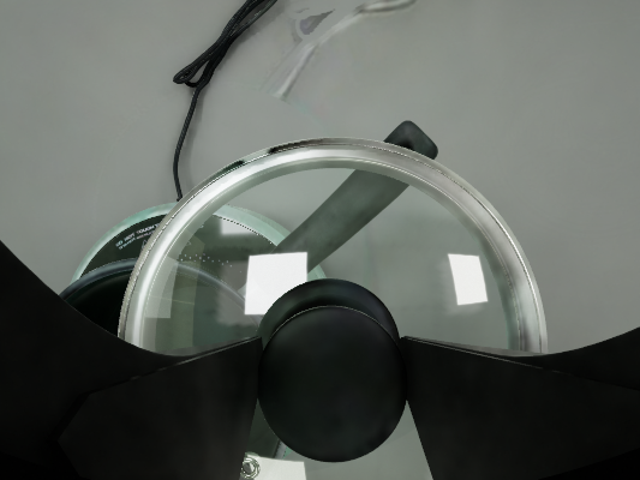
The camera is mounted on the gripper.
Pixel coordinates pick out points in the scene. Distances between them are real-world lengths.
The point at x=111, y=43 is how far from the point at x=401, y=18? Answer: I'd say 32.3 centimetres.
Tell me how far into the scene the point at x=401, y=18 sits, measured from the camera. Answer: 36.7 centimetres or so.
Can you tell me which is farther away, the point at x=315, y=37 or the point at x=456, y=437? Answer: Probably the point at x=315, y=37.
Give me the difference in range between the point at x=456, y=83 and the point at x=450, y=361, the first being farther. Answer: By about 28.7 centimetres.
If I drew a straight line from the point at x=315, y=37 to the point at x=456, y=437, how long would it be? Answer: Best guess: 39.7 centimetres.
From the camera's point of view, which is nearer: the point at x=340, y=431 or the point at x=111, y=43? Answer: The point at x=340, y=431 is the nearer one.
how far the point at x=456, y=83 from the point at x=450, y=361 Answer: That's roughly 36.3 centimetres.
